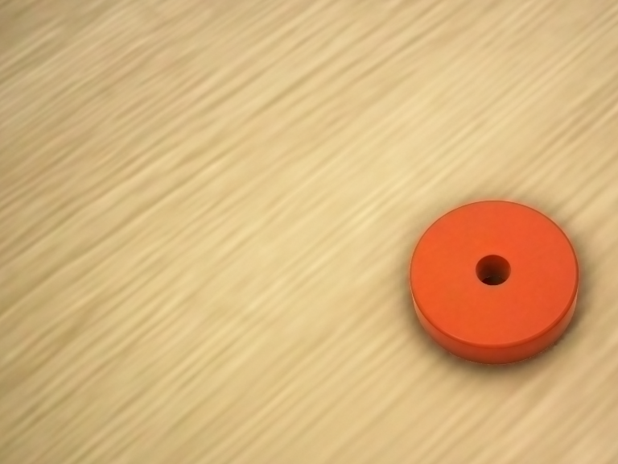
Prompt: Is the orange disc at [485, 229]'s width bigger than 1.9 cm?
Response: yes

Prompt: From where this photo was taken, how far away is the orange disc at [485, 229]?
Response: Somewhere near 21.2 cm.

